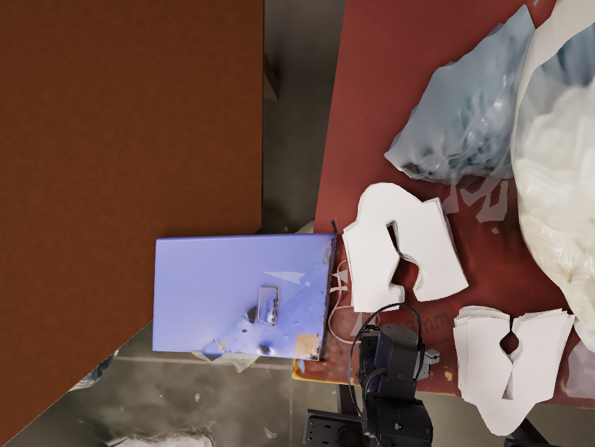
Measured from the camera, point [38, 202] is 29.0 inches away.
Along the camera's viewing axis, the light blue rectangular slab seen at [219, 315] is 28.1 inches out.
The distance separating point [557, 364] and point [155, 118] is roughly 39.1 inches.
The image puts point [14, 26] at a depth of 27.4 inches.
